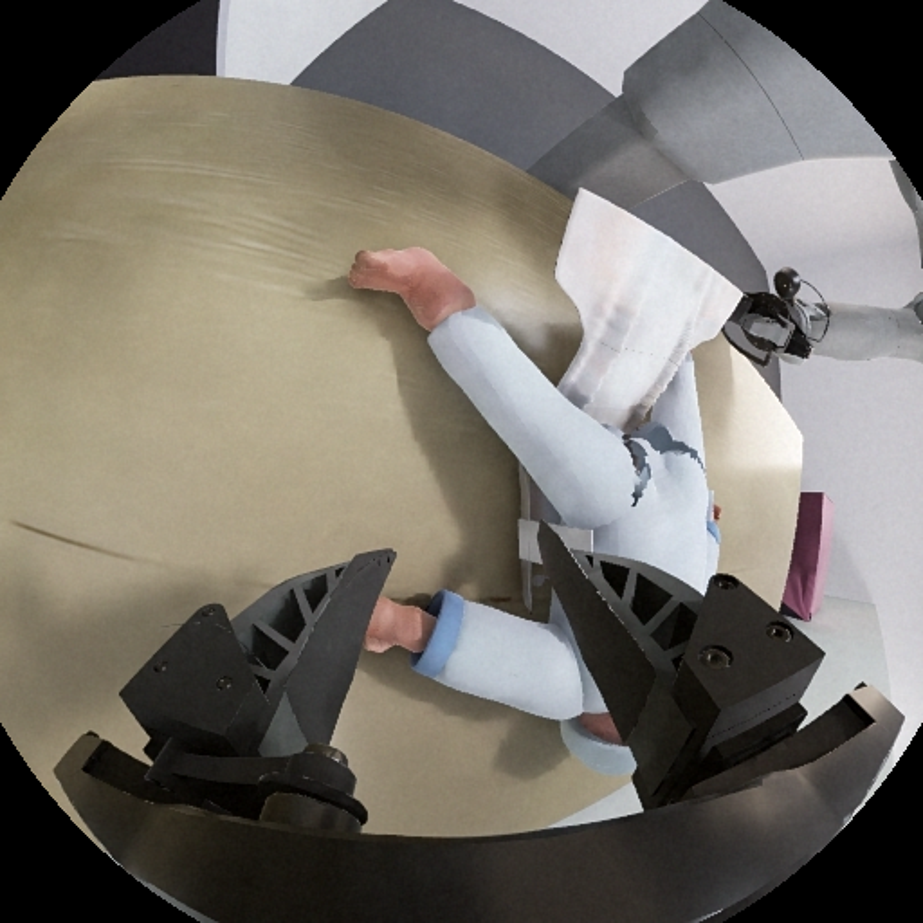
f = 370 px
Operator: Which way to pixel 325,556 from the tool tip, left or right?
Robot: left
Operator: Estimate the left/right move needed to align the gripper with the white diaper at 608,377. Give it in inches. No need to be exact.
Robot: Close to 5 in right.
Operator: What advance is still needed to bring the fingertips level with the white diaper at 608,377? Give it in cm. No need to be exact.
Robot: 15 cm ahead.
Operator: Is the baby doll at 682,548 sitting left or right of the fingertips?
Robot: Right, judging by the image.
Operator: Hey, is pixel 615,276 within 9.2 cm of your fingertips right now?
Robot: no
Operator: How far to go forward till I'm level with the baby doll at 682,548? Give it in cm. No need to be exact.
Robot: 10 cm more.
